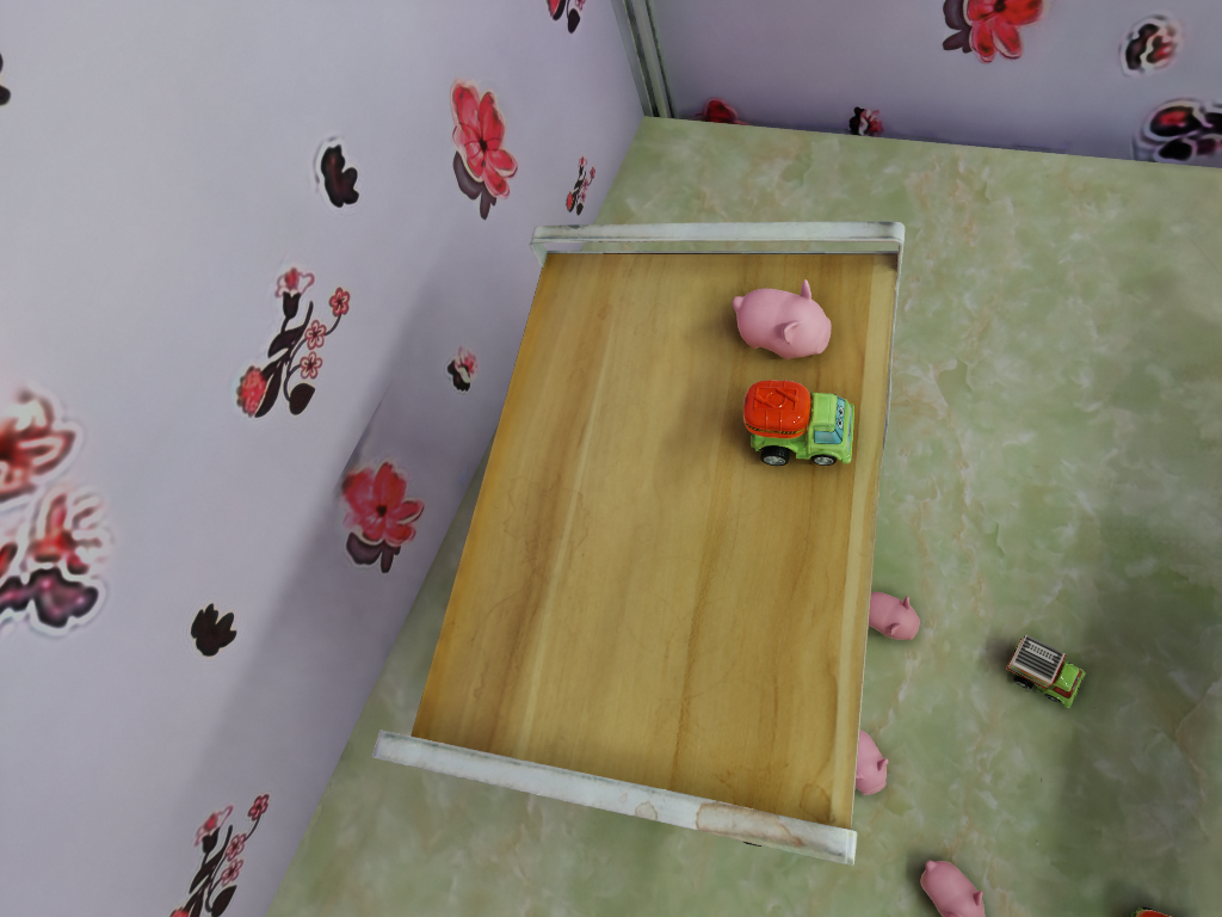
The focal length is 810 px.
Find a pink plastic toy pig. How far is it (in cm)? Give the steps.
Pixel: (792, 338)
Endpoints: (740, 331), (824, 314)
Span in the image = sqrt((824 - 740)^2 + (331 - 314)^2) = 86 px
True span: about 4.2 cm
Depth = focal length * true span / span in the image = 810 * 4.2 / 86 = 39.6 cm
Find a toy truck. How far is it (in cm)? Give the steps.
Pixel: (809, 436)
Endpoints: (744, 422), (853, 422)
Span in the image = 853 - 744 = 109 px
True span: about 5.2 cm
Depth = focal length * true span / span in the image = 810 * 5.2 / 109 = 38.6 cm
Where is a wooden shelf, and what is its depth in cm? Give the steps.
Pixel: (621, 471)
Endpoints: (613, 811), (659, 223)
Span in the image = sqrt((659 - 613)^2 + (811 - 223)^2) = 590 px
True span: about 29.1 cm
Depth = focal length * true span / span in the image = 810 * 29.1 / 590 = 40.0 cm
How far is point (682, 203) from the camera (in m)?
0.91
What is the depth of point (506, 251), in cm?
78.5
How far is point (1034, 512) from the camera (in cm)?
67.2
